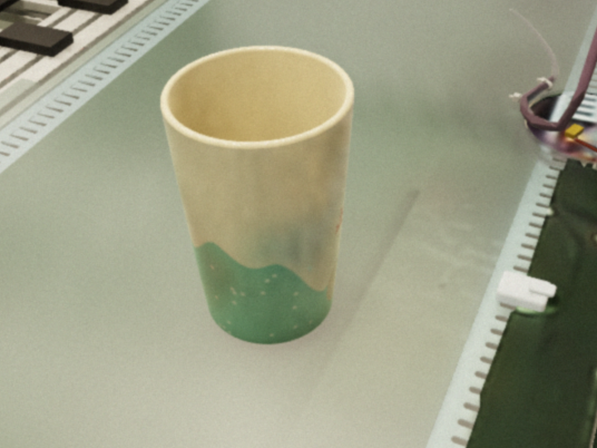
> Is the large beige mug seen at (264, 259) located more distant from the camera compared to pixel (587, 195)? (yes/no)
no
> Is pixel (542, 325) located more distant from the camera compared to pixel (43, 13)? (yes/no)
no
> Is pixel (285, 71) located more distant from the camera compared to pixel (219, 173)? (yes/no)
yes
